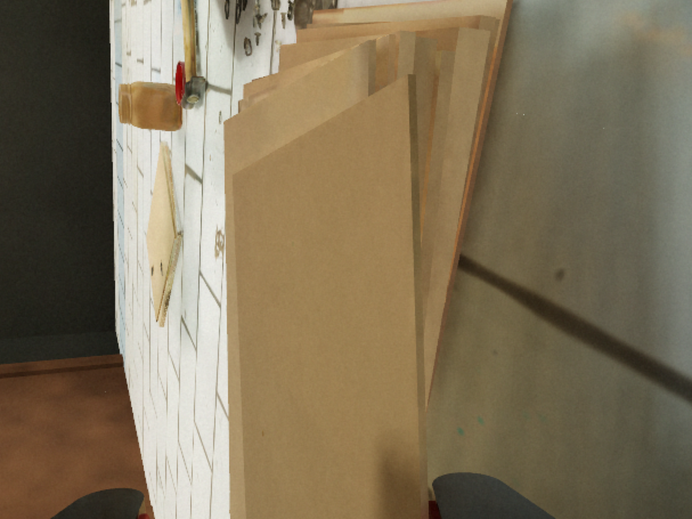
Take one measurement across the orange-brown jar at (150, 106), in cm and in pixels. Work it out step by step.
Actual size: about 7.1 cm
Opposite edges: (150, 82), (150, 130)
Apparent size = 130 - 82 = 48 px
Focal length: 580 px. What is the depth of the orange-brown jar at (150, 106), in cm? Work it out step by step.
Depth = focal length * actual size / apparent size = 580 * 7.1 / 48 = 85.8 cm
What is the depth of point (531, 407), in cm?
24.4
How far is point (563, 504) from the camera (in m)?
0.230
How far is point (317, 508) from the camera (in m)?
0.272
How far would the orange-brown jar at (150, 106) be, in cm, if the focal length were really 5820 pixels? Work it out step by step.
Depth = focal length * actual size / apparent size = 5820 * 7.1 / 48 = 860.9 cm
